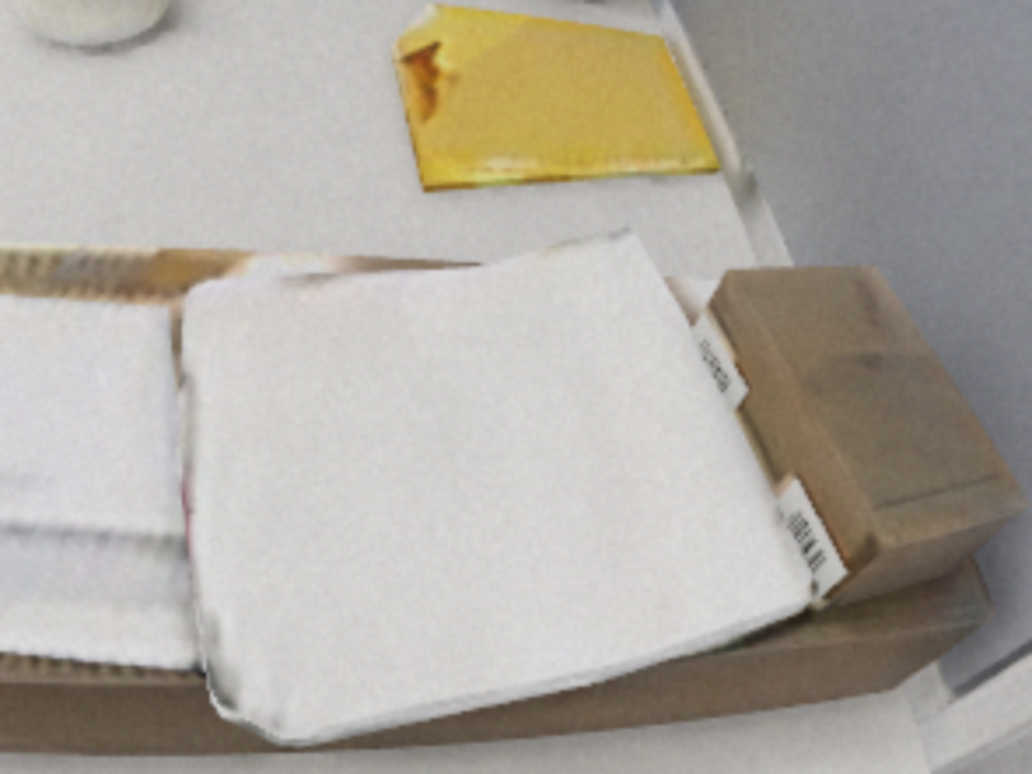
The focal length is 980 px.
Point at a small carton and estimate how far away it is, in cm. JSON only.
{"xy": [858, 520], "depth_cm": 32.1}
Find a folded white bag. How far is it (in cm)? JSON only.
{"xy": [379, 415], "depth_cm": 32.7}
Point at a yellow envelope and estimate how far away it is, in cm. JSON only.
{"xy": [495, 117], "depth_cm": 61.5}
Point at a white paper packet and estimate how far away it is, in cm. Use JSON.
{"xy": [29, 471], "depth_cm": 29.1}
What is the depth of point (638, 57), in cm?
71.8
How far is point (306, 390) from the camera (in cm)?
32.4
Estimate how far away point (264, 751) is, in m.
0.34
